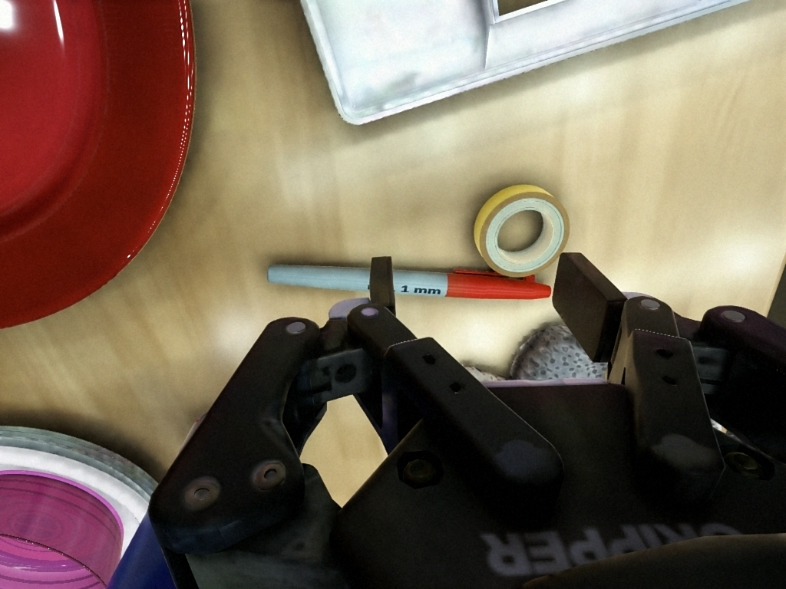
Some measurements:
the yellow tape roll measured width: 4.2 centimetres
